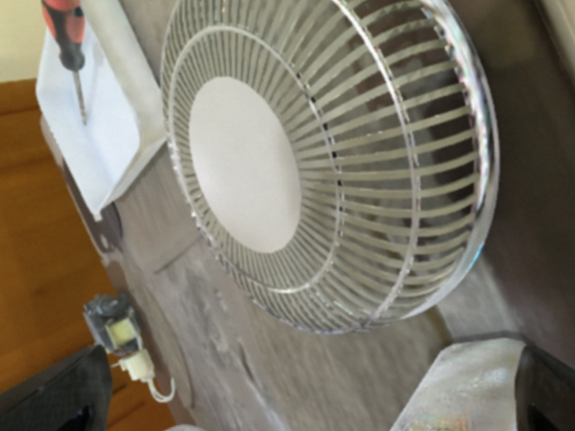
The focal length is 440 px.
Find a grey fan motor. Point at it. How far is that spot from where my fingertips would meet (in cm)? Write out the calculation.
Where the fingertips would meet: at (312, 371), depth ≈ 10.0 cm
Grey fan motor: at (104, 312), depth ≈ 55.6 cm
Forward = object depth - fingertip depth = 55.6 - 10.0 = 45.6 cm
Right of the fingertips ≈ -28.8 cm
Down from the fingertips ≈ 11.8 cm
Distance = √(forward² + right² + down²) = √(45.6² + (-28.8)² + 11.8²) = 55.2 cm
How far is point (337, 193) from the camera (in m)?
0.171
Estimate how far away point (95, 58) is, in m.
0.416
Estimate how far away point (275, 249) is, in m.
0.211
